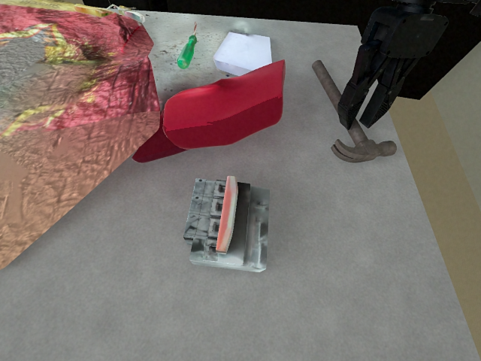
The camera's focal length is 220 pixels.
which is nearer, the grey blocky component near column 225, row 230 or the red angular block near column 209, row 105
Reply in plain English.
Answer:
For the grey blocky component near column 225, row 230 versus the red angular block near column 209, row 105, closer to the camera is the grey blocky component.
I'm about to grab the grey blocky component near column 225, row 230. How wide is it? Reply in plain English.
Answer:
The true width of the grey blocky component near column 225, row 230 is 9.8 cm.
